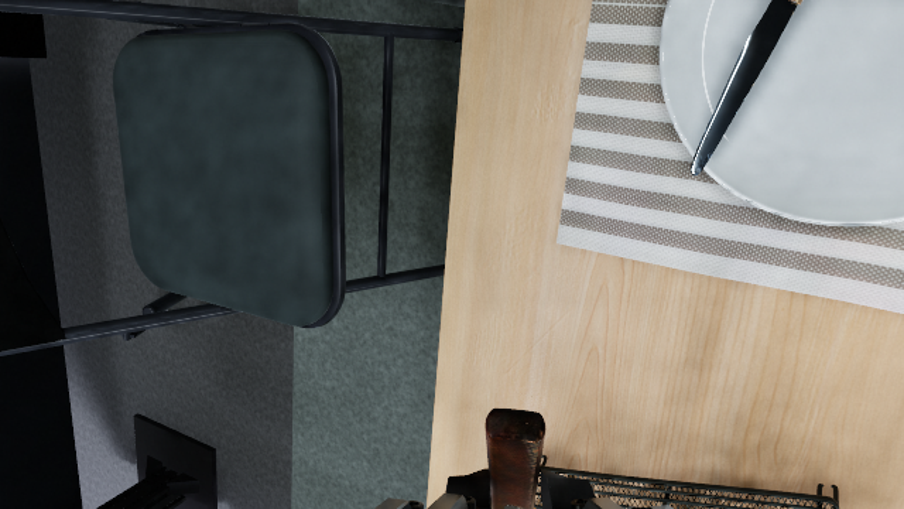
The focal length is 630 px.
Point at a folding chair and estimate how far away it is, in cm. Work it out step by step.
Position in the image: (245, 101)
Edge pixels: (231, 10), (231, 313)
Size in the image = 313 − 10 = 303 px
Real size ≈ 40.5 cm
Depth = focal length × real size ÷ size in the image = 630 × 40.5 ÷ 303 = 84.2 cm
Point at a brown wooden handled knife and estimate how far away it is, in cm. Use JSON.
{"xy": [762, 37], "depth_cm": 34.8}
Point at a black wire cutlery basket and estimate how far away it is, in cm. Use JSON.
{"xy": [721, 489], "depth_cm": 41.0}
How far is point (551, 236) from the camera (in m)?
0.46
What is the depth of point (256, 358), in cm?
151.3
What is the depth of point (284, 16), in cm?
88.0
